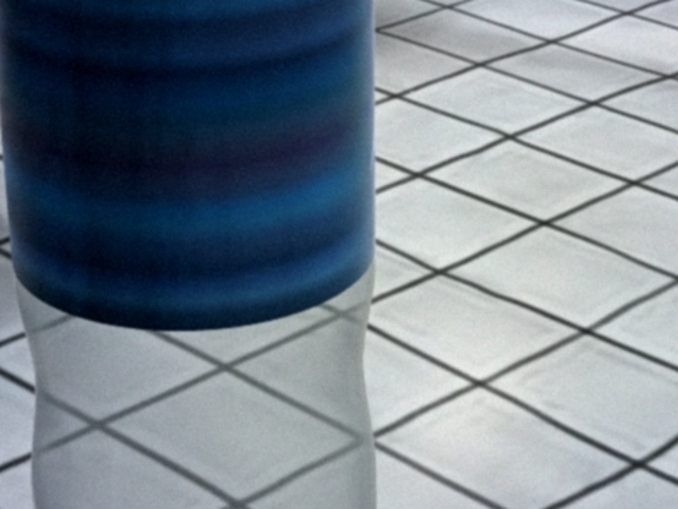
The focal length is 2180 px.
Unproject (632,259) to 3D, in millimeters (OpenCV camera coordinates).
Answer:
(77, 1, 573)

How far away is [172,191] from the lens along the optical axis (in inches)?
12.97

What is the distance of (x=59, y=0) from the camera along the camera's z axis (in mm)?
321

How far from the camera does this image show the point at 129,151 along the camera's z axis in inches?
12.89

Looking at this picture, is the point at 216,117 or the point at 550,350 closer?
the point at 216,117

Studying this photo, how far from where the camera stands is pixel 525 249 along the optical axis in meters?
0.579

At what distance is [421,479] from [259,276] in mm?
148

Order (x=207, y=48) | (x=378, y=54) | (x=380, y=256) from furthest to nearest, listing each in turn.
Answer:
(x=378, y=54) > (x=380, y=256) > (x=207, y=48)

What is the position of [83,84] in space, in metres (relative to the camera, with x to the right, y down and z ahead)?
(-0.038, -0.025, 0.325)

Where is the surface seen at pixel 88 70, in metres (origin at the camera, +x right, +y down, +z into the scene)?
(-0.037, -0.027, 0.324)

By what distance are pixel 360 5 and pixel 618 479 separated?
173mm

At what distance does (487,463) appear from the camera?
0.481 metres

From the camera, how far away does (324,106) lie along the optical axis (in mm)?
334

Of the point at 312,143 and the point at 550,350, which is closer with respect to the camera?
the point at 312,143

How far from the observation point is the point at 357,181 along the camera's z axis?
0.348m

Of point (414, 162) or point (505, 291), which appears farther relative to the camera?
point (414, 162)

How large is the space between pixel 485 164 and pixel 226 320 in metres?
0.300

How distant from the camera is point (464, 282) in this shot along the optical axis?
56.2 centimetres

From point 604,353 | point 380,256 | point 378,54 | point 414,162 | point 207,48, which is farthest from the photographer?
point 378,54

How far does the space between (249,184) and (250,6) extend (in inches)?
1.11

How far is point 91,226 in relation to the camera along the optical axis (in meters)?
0.335

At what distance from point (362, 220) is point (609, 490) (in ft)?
0.465

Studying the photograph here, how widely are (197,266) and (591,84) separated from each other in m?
0.370
